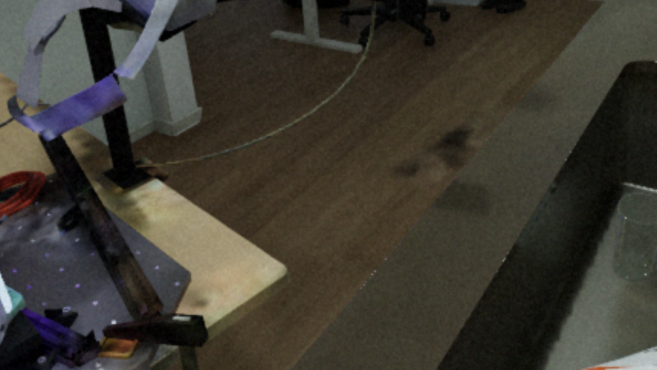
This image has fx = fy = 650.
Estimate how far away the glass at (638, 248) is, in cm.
86.4
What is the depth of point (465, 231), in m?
0.632
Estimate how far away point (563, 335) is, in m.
0.788
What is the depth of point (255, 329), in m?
1.772
